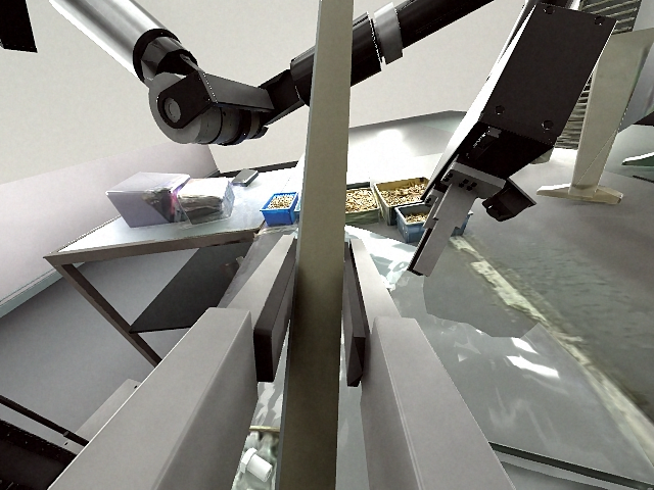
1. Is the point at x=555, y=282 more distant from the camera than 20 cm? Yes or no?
yes
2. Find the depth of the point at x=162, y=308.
approx. 111.8 cm
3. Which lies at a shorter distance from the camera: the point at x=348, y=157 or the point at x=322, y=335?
the point at x=322, y=335
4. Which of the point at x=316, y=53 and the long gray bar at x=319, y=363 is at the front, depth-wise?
the long gray bar at x=319, y=363
